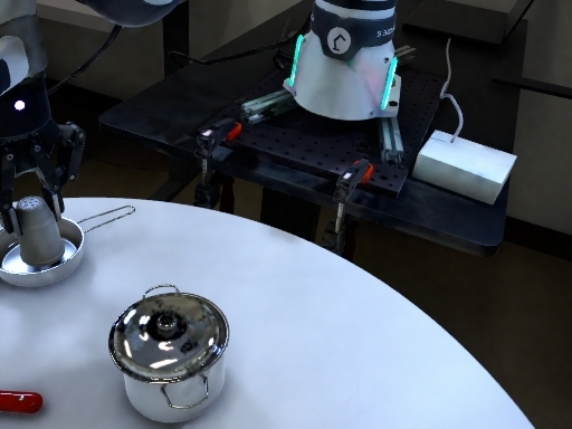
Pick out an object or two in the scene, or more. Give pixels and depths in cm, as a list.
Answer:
- grey cylinder [37,212]: 52.2 cm
- white box [489,177]: 67.2 cm
- lid [174,350]: 40.7 cm
- red-handled fork [7,401]: 42.7 cm
- silver pot [163,400]: 41.6 cm

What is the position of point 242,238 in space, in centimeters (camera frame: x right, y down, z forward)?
(-5.5, 3.1, 64.4)

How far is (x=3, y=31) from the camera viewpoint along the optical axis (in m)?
0.39

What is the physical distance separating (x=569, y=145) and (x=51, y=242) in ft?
5.38

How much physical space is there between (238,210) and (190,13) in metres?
0.76

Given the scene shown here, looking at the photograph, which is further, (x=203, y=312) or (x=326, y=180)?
(x=326, y=180)

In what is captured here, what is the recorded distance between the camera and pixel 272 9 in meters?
1.78

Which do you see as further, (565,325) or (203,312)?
(565,325)

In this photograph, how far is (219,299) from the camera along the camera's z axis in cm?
55.9

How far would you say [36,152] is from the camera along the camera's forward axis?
48.5 cm

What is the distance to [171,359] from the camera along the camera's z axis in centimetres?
40.1

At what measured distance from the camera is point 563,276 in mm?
1791

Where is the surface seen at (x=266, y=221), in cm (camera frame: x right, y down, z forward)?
(-3.2, 1.2, 83.5)

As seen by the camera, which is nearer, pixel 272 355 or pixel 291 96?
pixel 272 355

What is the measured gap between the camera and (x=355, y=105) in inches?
28.85

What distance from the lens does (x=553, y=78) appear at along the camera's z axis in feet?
5.14

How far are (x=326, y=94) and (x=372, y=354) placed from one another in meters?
0.38

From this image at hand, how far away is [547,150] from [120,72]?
5.600 feet
